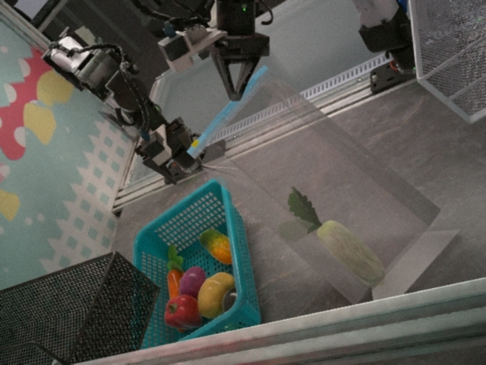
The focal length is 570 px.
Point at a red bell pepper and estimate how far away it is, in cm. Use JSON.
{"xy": [190, 318], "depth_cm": 107.4}
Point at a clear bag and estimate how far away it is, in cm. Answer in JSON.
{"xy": [336, 177], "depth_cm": 84.7}
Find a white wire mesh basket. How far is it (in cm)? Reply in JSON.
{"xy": [423, 23], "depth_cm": 60.4}
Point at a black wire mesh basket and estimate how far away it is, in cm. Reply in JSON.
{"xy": [113, 258], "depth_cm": 66.8}
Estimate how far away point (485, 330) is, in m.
0.341
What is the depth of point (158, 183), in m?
1.551
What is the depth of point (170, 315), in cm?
108.2
